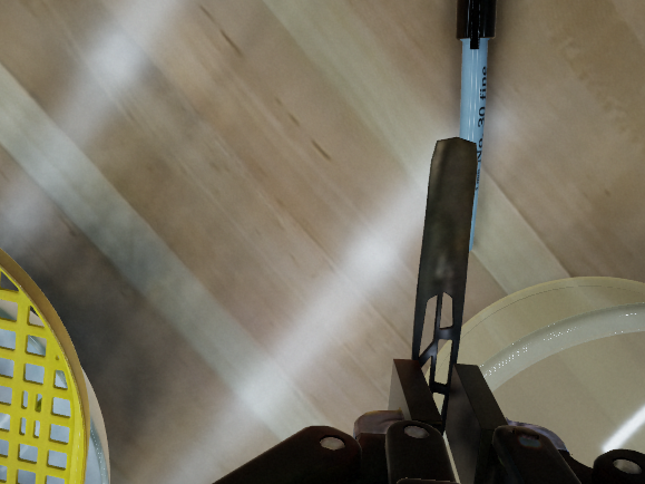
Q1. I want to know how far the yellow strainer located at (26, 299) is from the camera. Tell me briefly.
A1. It's 19.7 centimetres away.

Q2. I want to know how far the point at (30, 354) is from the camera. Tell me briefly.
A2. It's 20.2 centimetres away.

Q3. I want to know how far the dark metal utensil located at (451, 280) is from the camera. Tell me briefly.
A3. It's 16.1 centimetres away.

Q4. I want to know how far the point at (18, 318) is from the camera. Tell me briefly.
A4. It's 19.9 centimetres away.

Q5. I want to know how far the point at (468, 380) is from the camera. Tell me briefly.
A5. It's 15.3 centimetres away.

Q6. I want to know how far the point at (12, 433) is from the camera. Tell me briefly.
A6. It's 21.0 centimetres away.

